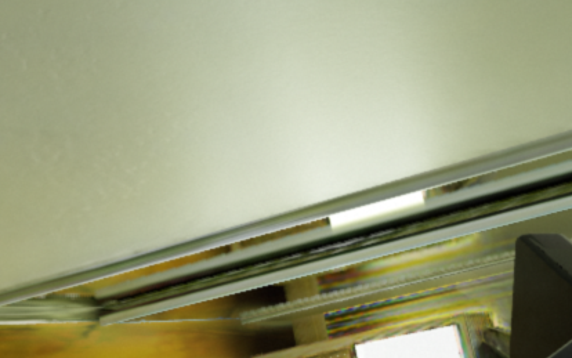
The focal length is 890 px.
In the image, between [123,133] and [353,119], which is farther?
[353,119]

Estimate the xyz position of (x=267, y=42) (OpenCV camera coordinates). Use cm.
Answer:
(-1.3, -9.5, 62.0)

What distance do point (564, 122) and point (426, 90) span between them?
30.6 cm

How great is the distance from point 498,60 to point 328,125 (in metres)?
0.17

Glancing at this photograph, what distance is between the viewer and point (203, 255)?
1839mm

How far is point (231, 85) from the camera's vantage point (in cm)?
68.9

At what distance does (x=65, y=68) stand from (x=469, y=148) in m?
0.61

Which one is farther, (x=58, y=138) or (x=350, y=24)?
(x=58, y=138)

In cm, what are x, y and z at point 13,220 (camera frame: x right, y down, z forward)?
(-30.1, 4.6, 97.0)

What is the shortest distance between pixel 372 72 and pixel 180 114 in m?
0.16

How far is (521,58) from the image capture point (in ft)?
2.54

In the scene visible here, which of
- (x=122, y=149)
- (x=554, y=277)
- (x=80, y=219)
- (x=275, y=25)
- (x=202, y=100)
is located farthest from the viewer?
(x=80, y=219)

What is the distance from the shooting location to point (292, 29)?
60.8 centimetres

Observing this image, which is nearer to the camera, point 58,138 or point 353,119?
point 58,138

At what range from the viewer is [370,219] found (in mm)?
1814

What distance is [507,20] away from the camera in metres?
0.68

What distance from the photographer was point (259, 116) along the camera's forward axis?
30.81 inches

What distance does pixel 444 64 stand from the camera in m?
0.75

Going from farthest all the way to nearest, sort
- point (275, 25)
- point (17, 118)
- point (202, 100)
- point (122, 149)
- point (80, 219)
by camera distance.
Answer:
point (80, 219)
point (122, 149)
point (202, 100)
point (17, 118)
point (275, 25)

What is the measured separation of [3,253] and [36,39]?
655mm

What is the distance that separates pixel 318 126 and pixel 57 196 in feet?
0.93

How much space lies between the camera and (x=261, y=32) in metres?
0.60

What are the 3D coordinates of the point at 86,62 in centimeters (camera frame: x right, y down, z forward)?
(-13.2, -7.7, 58.9)
